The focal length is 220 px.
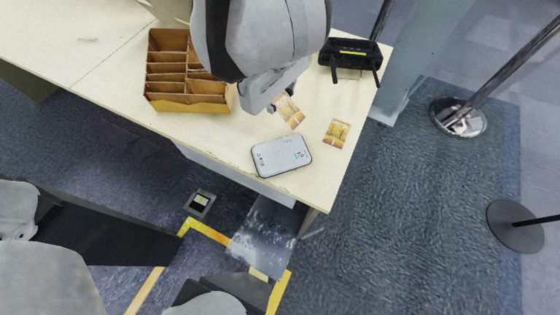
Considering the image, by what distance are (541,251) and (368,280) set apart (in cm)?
93.2

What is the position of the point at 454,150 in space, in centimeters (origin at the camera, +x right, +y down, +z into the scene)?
(111.0, -4.4, 140.3)

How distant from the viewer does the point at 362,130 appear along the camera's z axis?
4.797ft

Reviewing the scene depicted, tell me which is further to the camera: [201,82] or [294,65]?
[201,82]

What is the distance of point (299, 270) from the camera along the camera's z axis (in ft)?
3.553

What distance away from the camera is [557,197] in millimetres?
1274

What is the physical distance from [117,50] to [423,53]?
132.8 centimetres

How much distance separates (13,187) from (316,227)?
108.1 cm

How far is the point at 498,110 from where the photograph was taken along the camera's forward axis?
1555 mm

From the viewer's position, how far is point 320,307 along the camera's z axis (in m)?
1.017

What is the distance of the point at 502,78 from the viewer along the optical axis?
3.802ft

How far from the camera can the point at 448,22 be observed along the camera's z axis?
3.190 feet

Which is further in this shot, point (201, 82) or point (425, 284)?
point (425, 284)

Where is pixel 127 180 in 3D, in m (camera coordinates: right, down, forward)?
(-0.881, 0.133, 1.279)

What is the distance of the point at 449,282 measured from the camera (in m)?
1.070

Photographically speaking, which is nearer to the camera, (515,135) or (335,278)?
(335,278)

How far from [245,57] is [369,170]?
1.237m
